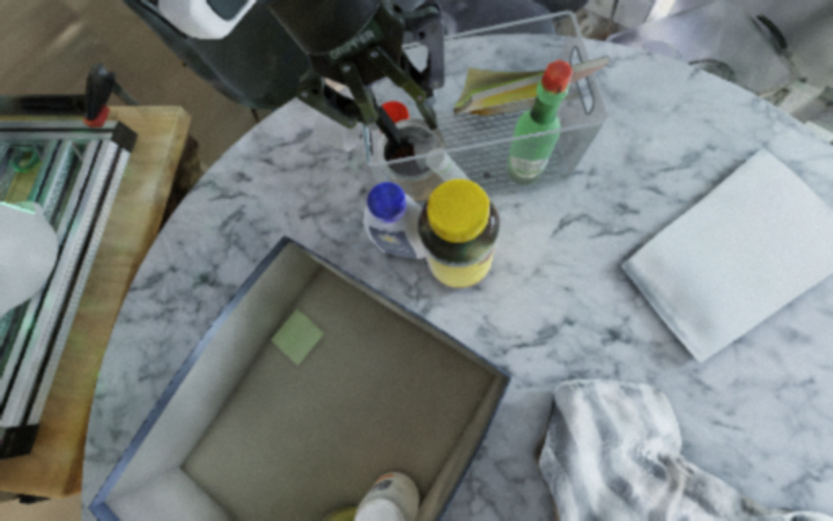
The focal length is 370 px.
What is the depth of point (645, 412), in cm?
39.7
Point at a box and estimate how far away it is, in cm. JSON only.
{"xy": [324, 414], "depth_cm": 44.5}
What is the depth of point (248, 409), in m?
0.46
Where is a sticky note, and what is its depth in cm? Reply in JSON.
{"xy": [298, 345], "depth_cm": 46.9}
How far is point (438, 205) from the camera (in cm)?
33.1
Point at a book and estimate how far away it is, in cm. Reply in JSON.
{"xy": [484, 90], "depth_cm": 36.9}
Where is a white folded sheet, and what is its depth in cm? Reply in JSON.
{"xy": [697, 275], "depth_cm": 42.7}
